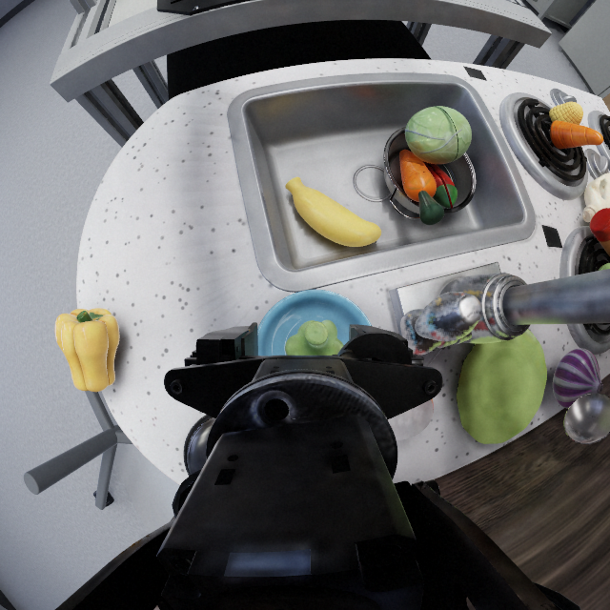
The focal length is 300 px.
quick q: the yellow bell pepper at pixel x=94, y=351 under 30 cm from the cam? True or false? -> True.
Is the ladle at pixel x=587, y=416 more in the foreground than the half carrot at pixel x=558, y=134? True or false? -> True.
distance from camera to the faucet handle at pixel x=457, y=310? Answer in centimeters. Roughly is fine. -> 11 cm.
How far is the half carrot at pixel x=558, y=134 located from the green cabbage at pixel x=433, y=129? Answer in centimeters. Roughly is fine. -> 15 cm.
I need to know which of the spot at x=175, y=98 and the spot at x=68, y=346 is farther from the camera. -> The spot at x=175, y=98.
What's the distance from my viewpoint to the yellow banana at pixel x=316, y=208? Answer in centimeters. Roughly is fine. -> 25 cm.
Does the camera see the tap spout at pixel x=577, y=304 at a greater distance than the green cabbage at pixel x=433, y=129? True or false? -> False.
